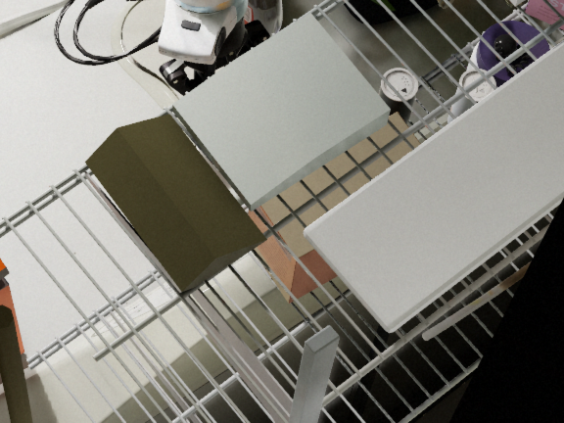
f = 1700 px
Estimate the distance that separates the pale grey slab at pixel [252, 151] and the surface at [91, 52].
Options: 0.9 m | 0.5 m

0.9 m

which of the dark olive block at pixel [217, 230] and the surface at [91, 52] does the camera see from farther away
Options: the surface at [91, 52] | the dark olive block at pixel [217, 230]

the surface at [91, 52]

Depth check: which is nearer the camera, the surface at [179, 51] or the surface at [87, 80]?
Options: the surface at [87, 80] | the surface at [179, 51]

the surface at [179, 51]

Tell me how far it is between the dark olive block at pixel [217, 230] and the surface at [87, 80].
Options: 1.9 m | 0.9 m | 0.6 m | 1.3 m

0.9 m

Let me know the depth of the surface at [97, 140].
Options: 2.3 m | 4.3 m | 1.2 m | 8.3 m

2.3 m

